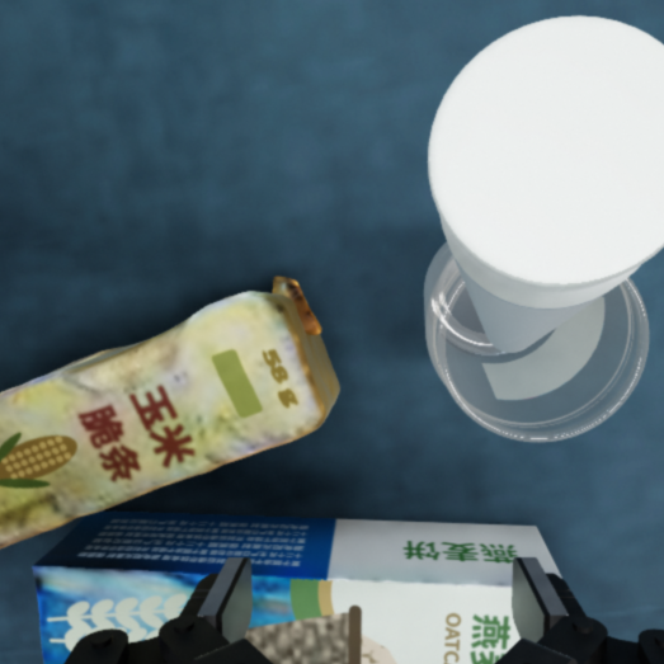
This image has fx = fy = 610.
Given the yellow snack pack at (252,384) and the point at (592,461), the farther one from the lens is the point at (592,461).
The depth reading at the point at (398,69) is 244 millimeters.
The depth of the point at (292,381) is 222 millimeters.
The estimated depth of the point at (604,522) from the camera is 265 millimeters.
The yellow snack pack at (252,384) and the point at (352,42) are 140 millimeters apart.
